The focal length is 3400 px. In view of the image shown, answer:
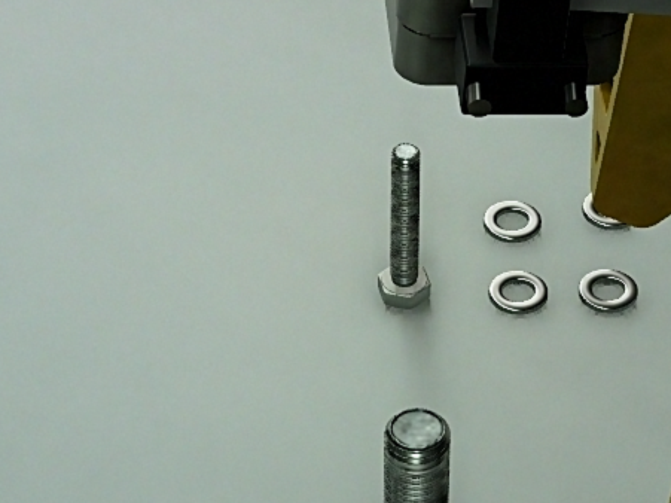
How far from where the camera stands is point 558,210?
45.89 inches

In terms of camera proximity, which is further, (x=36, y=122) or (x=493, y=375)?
(x=36, y=122)

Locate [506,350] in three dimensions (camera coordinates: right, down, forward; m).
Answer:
(0.056, 0.032, 1.115)

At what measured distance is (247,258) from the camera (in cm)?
114.9

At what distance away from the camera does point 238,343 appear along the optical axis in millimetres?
1118

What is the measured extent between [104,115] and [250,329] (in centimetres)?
12.3

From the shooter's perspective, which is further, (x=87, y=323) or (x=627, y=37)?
(x=87, y=323)

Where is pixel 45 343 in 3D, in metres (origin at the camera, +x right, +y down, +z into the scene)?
(-0.095, 0.030, 1.118)

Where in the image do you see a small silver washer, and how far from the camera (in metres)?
(627, 302), 1.127 metres

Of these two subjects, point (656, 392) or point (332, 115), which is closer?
point (656, 392)

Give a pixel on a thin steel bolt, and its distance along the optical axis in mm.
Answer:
(397, 280), 1125 mm

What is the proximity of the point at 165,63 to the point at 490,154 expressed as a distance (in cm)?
12.6

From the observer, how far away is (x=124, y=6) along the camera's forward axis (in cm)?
125.0

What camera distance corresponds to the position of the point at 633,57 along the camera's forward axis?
0.685 m

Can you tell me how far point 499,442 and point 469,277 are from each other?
0.078 metres

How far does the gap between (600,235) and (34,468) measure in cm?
21.4

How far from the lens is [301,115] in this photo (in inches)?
47.40

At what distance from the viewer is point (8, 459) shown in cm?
107.9

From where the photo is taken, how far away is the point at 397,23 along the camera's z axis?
60.2 cm
